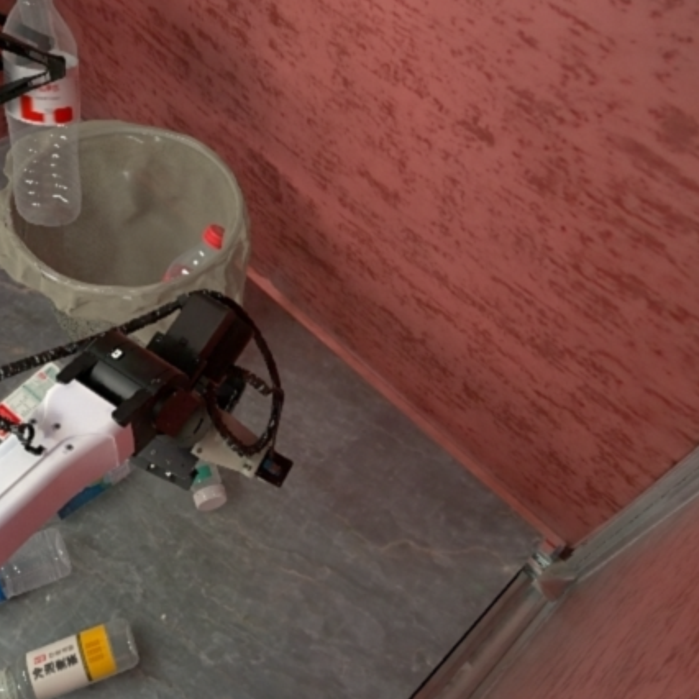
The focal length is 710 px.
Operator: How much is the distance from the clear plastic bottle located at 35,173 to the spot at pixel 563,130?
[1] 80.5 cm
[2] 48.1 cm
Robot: [2] 48.1 cm
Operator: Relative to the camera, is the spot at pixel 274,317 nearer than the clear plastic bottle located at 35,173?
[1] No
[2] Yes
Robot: [1] No
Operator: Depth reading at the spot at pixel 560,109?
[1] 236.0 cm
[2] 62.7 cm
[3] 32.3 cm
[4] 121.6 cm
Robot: [2] 62.7 cm
